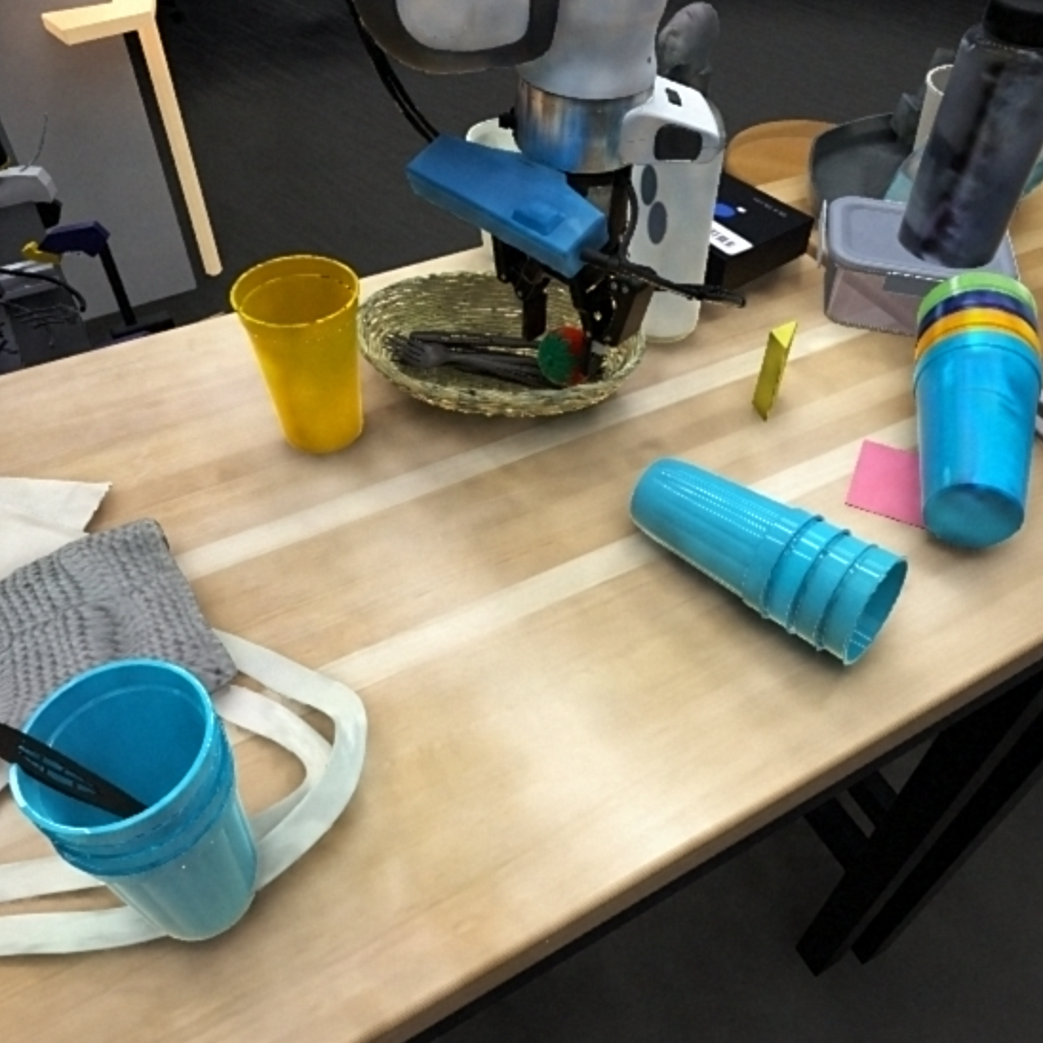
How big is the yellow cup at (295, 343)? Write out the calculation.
Real size ≈ 14.0 cm
Edge pixels: (294, 257), (297, 448)
Size in pixels = sqrt((297 - 294)^2 + (448 - 257)^2) = 191 px
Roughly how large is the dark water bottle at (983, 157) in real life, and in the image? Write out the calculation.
Real size ≈ 17.6 cm
Edge pixels: (946, 268), (1022, 45)
Size in pixels = sqrt((1022 - 946)^2 + (268 - 45)^2) = 236 px
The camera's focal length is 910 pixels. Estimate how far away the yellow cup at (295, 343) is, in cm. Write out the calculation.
Depth = focal length * real size / size in pixels = 910 * 14.0 / 191 = 66.7 cm
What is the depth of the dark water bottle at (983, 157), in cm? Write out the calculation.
Depth = focal length * real size / size in pixels = 910 * 17.6 / 236 = 67.9 cm
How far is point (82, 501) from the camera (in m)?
0.636
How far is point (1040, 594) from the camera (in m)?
0.625
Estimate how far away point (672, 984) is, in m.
1.331
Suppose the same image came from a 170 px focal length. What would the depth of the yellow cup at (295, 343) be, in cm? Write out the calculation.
Depth = focal length * real size / size in pixels = 170 * 14.0 / 191 = 12.5 cm
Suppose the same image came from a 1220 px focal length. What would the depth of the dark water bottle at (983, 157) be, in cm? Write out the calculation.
Depth = focal length * real size / size in pixels = 1220 * 17.6 / 236 = 91.0 cm
